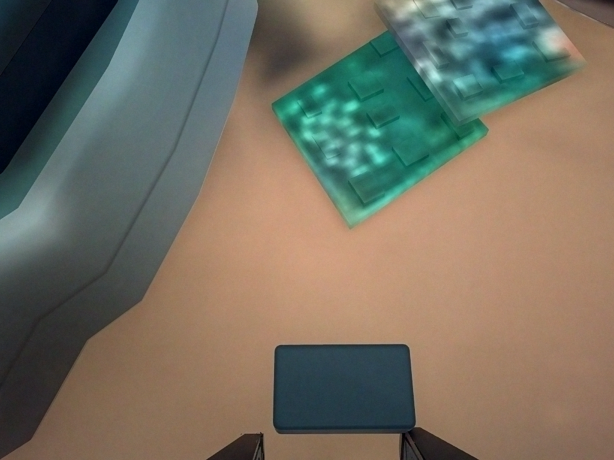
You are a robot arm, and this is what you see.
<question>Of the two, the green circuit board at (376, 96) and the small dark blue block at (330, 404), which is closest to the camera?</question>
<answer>Between the green circuit board at (376, 96) and the small dark blue block at (330, 404), the lens is nearest to the small dark blue block.</answer>
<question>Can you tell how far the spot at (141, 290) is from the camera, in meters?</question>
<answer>In this image, the depth of the spot at (141, 290) is roughly 0.118 m.</answer>
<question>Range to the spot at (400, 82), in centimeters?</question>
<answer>The distance between the lens and the spot at (400, 82) is 14.4 cm.</answer>
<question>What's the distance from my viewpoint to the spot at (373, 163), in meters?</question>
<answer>Measured from the camera, the spot at (373, 163) is 0.134 m away.</answer>
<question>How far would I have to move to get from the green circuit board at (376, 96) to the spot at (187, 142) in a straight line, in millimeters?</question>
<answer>The distance from the green circuit board at (376, 96) to the spot at (187, 142) is 51 mm.</answer>
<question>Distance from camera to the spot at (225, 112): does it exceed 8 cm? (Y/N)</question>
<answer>Y</answer>
